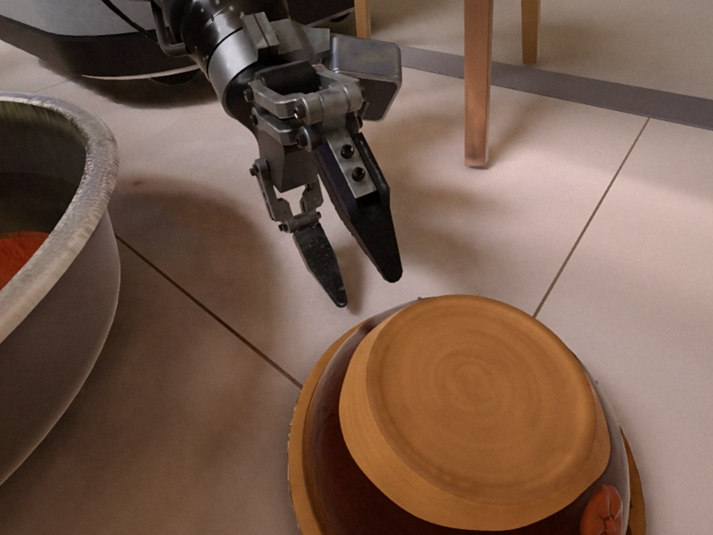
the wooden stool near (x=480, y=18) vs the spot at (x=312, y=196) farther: wooden stool near (x=480, y=18)
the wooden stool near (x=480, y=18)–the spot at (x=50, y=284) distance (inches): 13.3
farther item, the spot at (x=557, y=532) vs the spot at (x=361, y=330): spot at (x=361, y=330)
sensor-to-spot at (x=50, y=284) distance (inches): 5.4
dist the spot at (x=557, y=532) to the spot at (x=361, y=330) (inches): 4.0
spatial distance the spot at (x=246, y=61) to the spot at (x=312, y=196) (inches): 3.5
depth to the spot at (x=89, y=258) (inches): 7.4
